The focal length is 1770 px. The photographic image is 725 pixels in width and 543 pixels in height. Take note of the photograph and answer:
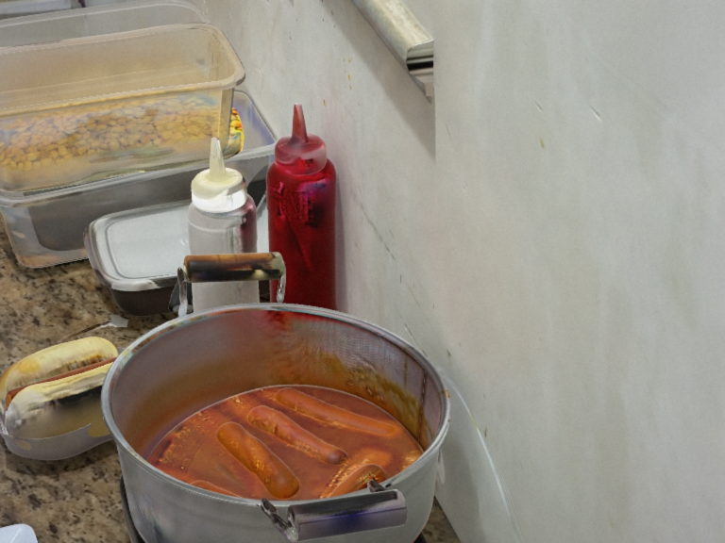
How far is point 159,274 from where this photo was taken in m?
1.70

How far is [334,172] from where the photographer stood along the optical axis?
1.61 metres

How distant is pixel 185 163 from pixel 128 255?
0.12 m

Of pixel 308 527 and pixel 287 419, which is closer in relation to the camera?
pixel 308 527

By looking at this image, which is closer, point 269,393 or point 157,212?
point 269,393

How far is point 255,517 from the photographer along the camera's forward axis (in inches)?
48.67

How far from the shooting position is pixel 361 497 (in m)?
1.20

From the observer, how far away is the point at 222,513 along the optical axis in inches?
48.83

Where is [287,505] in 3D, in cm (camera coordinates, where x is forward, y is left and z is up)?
(122.3, 5.2, -16.2)

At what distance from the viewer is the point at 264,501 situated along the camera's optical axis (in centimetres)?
121.4

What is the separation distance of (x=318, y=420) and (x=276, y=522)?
251 mm

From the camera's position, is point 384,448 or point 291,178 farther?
point 291,178

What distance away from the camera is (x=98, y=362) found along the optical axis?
1589mm

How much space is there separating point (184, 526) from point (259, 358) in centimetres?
23.3

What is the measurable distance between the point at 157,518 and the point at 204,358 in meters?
0.20

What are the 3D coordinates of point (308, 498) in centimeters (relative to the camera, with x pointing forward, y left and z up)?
(134.7, 4.1, -17.3)

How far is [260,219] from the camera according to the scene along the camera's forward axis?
1788mm
